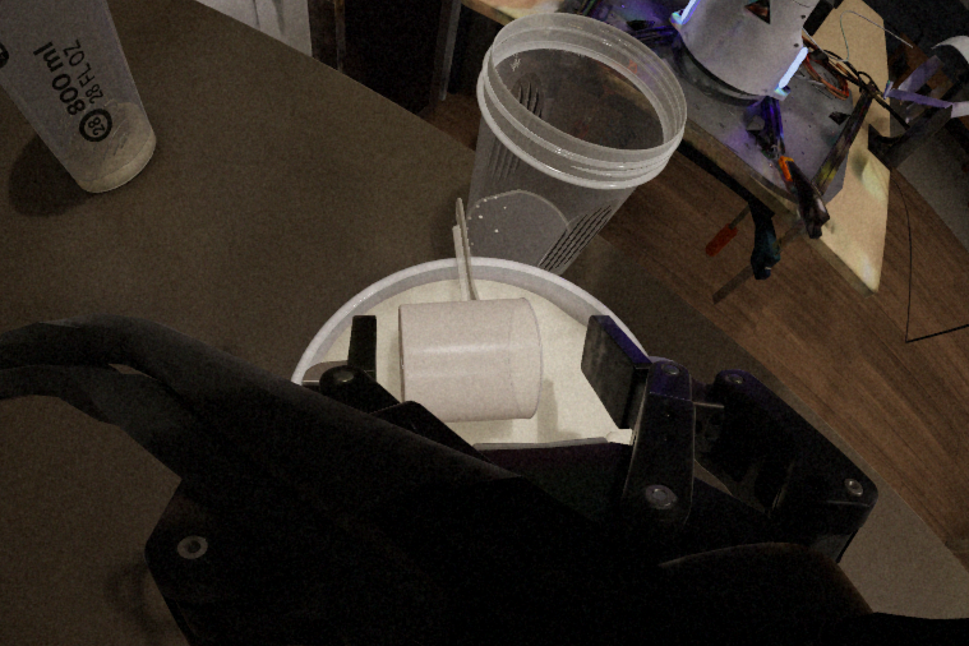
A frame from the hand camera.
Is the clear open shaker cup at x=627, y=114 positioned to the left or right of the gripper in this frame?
right
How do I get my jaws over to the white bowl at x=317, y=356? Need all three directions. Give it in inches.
left: 2.4, down: 0.8 and forward: 1.0
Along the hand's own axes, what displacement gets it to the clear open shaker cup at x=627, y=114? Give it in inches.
right: 3.5, up: 3.0 and forward: 3.5
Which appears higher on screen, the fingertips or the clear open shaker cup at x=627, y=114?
the clear open shaker cup at x=627, y=114
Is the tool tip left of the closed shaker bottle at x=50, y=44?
no
